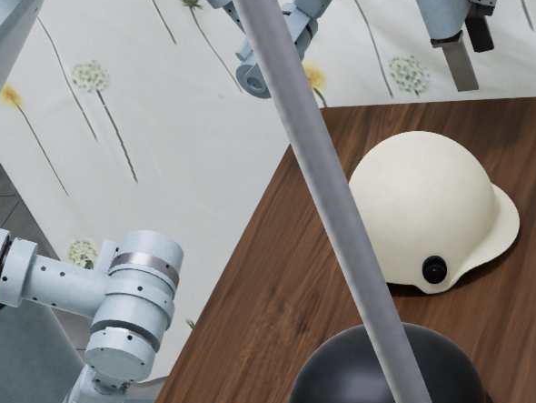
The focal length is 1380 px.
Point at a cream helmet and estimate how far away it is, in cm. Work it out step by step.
Location: (456, 225)
Edges: (383, 141), (468, 270)
Size in the image = sqrt((468 - 383)**2 + (270 - 141)**2) = 154 px
Actual size ~ 20.6 cm
Distance = focal length * actual size / size in the image = 1380 * 20.6 / 154 = 184.6 cm
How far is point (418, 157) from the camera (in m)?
1.80
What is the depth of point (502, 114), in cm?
208.5
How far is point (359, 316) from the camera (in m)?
1.85
